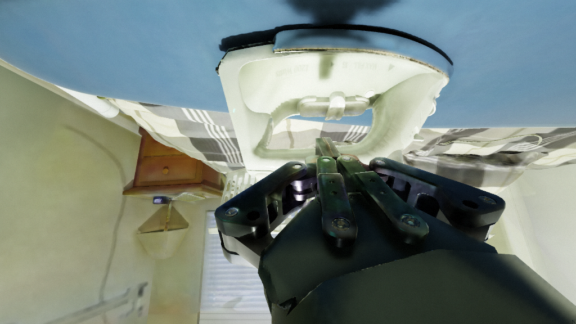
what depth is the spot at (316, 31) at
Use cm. approximately 18.3cm
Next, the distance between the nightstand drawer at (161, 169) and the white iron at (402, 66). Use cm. approximately 191.6cm
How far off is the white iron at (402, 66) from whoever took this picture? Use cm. approximately 19.7cm
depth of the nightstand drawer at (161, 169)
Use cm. approximately 172.3cm
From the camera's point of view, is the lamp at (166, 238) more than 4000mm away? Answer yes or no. no
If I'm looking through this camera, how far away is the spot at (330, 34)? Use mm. approximately 183mm
